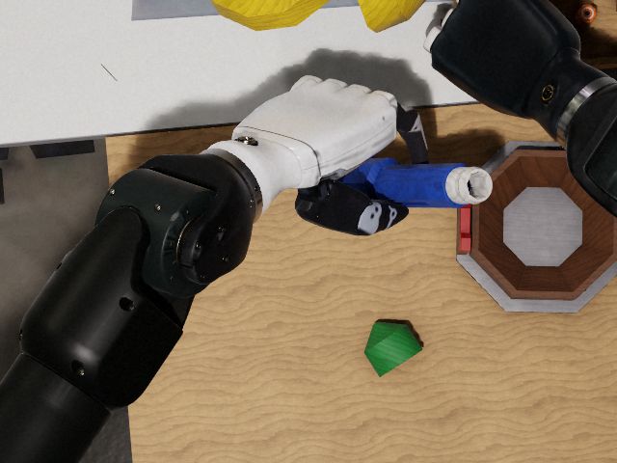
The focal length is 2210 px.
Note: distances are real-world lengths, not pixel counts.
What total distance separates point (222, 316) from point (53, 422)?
341 mm

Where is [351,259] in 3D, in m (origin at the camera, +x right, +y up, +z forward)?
(0.031, -0.021, 1.600)

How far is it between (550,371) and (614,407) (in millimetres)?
52

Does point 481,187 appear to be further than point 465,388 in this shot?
No

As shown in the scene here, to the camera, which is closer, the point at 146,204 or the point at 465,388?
the point at 146,204

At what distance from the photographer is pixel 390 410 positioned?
5.220 ft

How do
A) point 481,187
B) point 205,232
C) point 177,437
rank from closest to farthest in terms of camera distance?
point 205,232, point 481,187, point 177,437

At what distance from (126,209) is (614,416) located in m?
0.47

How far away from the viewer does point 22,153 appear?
2.37 metres

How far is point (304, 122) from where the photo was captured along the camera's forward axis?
139.8 cm

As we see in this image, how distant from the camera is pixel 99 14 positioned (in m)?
1.61

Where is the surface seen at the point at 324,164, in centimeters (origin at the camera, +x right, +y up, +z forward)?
(1.0, 4.2, 138.2)

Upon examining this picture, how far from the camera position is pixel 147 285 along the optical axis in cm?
131.4

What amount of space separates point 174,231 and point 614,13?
18.29 inches

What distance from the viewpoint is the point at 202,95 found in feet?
5.28

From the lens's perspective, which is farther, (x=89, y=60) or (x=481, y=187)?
(x=89, y=60)

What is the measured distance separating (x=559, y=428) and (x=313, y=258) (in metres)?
0.21

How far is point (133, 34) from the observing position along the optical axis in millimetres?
1613

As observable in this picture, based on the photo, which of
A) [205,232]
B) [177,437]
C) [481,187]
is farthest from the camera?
[177,437]

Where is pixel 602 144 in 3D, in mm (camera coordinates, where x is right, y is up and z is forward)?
(183, 55, 1381)

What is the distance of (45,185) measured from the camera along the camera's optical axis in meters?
2.37

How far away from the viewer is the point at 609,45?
5.260 feet

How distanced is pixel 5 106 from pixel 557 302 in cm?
42.5
